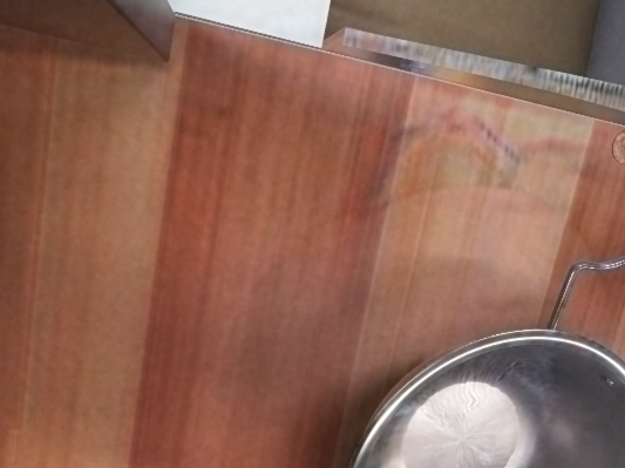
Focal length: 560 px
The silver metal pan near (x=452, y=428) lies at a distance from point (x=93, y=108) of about 13.8 cm.
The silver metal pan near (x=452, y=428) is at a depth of 17.5 cm.
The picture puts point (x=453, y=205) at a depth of 16.2 cm.
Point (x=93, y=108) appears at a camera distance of 13.9 cm.
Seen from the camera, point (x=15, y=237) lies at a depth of 14.1 cm.
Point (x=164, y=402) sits 15.6 cm from the camera.
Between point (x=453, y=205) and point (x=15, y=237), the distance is 11.5 cm.
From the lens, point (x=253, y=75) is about 14.5 cm away.
